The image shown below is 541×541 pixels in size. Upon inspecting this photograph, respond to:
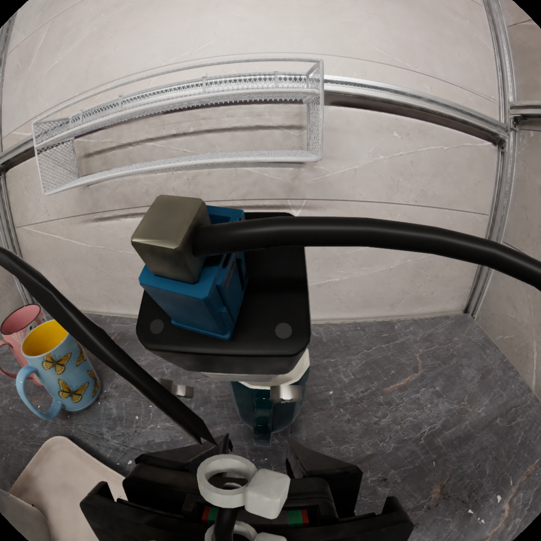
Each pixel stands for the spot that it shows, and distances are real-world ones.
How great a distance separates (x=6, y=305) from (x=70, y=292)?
0.238 m

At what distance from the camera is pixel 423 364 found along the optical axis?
0.340 metres

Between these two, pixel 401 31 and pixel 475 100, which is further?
pixel 475 100

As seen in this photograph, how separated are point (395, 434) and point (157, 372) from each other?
35.2 centimetres

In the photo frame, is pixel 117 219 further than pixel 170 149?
Yes

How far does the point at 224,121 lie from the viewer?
1.140ft

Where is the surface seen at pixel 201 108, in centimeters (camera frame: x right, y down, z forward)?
(-11.3, -26.2, 33.6)

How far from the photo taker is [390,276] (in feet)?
1.500

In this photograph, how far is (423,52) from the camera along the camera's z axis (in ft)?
0.864

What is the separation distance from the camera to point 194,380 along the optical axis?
33.4cm

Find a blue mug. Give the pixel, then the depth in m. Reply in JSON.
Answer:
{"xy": [65, 385], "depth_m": 0.224}

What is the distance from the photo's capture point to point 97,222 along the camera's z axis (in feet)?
1.379

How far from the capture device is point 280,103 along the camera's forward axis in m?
0.334

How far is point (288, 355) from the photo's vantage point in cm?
3.8

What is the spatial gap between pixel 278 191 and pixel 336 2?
373mm

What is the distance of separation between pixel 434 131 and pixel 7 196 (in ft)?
3.312

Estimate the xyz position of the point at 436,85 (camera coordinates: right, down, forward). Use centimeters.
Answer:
(29.8, -33.4, 29.2)
